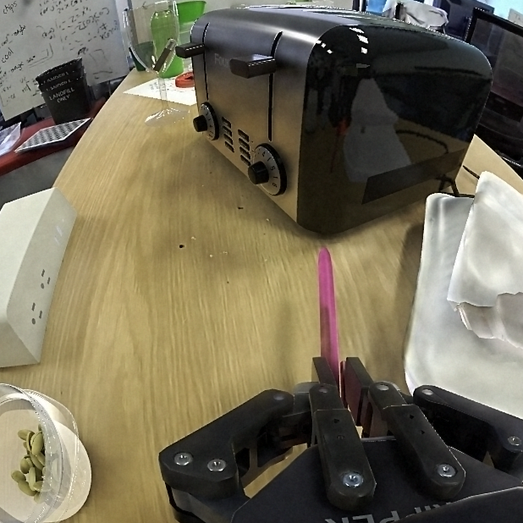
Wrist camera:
You point straight at the white box near 2,296 after moving 249 mm left and 40 mm up.
Ignoring sideways offset, the white box near 2,296 is ahead of the fingertips along the gripper's axis by 22 mm.
